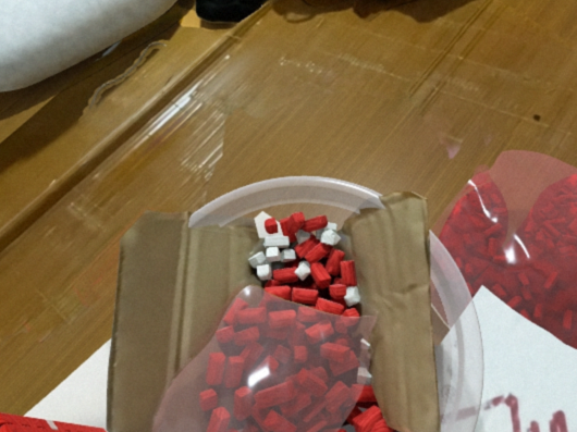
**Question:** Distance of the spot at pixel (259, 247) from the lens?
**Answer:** 278 millimeters

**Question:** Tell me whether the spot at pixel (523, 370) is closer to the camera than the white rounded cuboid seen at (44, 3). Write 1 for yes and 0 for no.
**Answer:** 1

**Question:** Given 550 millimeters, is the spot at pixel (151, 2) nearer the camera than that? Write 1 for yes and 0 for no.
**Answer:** 0

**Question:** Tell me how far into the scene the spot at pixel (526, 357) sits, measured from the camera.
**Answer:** 253 millimeters

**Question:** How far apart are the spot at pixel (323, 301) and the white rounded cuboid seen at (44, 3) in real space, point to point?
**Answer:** 1022 millimeters

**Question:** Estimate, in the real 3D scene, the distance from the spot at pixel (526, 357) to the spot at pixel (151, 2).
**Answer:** 1064 millimeters

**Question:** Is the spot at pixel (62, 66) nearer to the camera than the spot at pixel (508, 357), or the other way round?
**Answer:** The spot at pixel (508, 357)

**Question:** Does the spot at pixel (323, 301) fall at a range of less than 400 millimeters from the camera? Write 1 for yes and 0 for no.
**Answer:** 1

